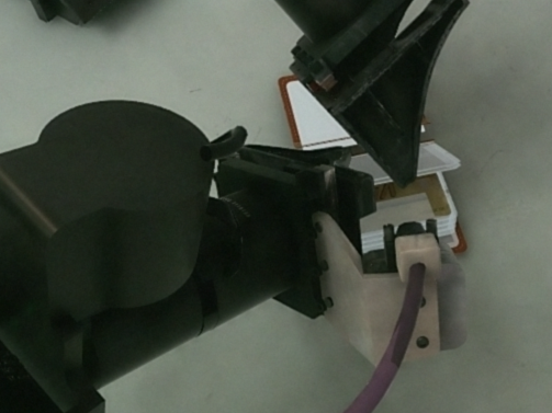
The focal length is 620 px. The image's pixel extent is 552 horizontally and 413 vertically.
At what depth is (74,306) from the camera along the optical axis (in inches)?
8.76

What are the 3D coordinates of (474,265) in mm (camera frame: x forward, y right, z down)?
(432, 143, 42)

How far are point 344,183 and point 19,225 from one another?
0.148 meters

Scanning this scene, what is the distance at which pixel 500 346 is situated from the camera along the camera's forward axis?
0.404 m

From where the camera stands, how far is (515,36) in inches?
21.12

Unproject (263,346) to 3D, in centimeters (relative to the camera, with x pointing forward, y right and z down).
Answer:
(41.2, -0.6, 9.2)

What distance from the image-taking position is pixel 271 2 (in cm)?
56.3

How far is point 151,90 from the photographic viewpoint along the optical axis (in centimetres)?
51.8

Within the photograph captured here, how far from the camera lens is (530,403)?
1.264ft

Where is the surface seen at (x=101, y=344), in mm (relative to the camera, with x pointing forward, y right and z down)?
(253, -66, 54)

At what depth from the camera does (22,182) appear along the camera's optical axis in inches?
7.76

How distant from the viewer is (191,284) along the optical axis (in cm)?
27.4

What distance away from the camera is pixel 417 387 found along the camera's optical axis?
394 millimetres

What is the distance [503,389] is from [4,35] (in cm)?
48.3

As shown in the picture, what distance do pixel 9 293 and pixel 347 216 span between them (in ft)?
0.483
